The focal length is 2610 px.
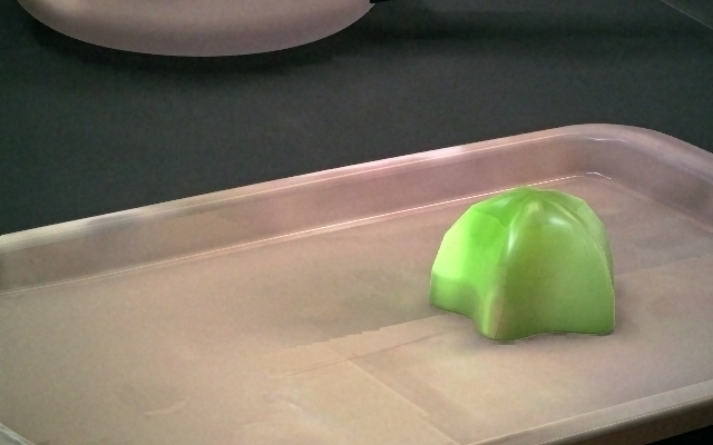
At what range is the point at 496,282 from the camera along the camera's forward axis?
539 millimetres

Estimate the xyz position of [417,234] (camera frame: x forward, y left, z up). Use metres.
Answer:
(0.600, -0.014, -0.003)

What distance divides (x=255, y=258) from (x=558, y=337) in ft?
0.255

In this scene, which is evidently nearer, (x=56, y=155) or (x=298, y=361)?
(x=298, y=361)

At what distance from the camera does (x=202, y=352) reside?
0.534m

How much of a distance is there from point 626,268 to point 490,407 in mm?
83

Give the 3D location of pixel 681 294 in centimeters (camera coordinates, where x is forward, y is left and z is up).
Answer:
(56.8, -7.1, -1.6)

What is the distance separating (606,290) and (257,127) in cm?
16.6

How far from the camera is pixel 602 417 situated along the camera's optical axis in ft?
1.582

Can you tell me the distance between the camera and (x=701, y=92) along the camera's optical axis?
2.350ft

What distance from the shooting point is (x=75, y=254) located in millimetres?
572

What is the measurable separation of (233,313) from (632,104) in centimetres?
19.0

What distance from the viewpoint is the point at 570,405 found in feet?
1.681

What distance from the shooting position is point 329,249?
0.590 meters

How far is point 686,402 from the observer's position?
1.607 feet

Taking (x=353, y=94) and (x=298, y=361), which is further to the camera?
(x=353, y=94)

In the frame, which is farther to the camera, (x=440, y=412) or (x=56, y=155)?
(x=56, y=155)

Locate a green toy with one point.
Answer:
(541, 280)
